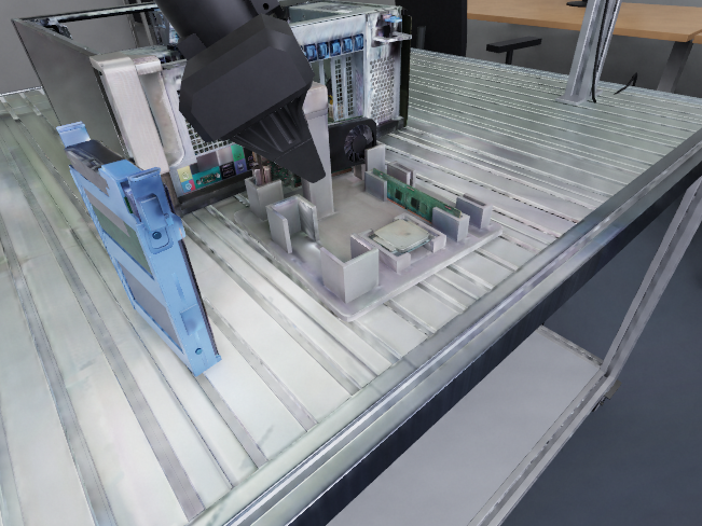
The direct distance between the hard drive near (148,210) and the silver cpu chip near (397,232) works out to 24.5 cm.
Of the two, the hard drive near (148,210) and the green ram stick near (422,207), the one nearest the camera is the hard drive.
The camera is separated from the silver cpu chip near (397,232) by 41.8 cm.
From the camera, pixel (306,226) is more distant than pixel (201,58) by 24.3 cm.
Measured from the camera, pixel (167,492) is 25.3 cm away.
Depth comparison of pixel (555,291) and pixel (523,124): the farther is pixel (523,124).
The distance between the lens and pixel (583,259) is 40.8 cm.
